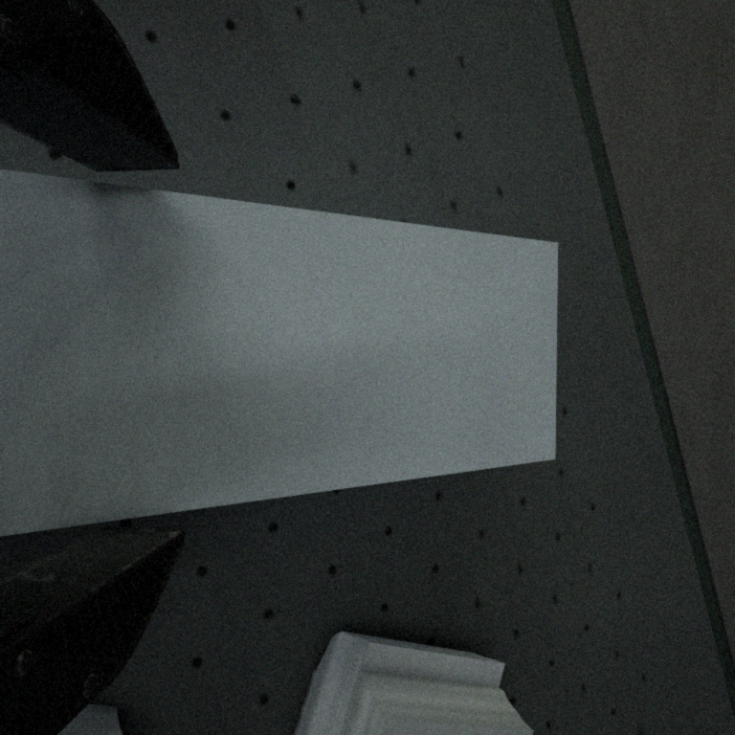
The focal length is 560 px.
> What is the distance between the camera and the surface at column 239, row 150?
28.0 centimeters.
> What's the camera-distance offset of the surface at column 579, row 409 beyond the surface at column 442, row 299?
18.2 centimeters.
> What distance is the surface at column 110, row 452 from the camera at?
16.7 centimeters.
